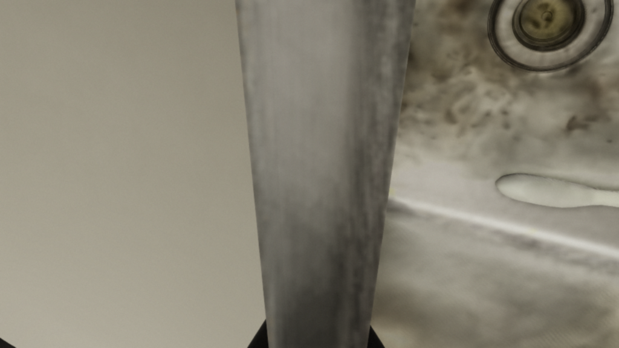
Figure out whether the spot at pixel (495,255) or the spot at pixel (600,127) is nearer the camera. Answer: the spot at pixel (600,127)
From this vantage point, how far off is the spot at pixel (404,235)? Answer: about 564 mm
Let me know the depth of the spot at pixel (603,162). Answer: about 486 mm
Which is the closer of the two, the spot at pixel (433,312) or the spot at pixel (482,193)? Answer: the spot at pixel (433,312)
